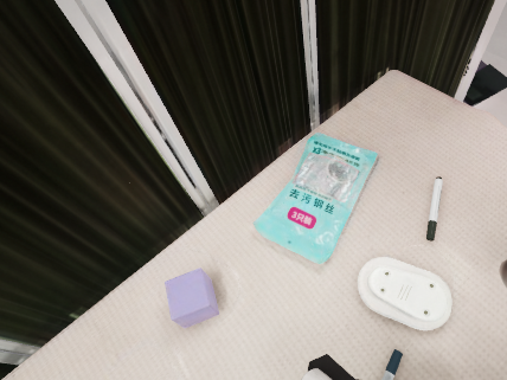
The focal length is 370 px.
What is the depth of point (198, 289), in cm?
64.0
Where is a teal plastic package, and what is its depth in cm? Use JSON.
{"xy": [331, 169], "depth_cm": 78.4}
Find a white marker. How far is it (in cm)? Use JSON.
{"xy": [438, 190], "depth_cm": 74.3}
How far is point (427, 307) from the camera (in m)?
0.613
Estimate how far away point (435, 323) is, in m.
0.606
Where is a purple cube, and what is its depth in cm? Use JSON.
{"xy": [193, 298], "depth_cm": 63.2}
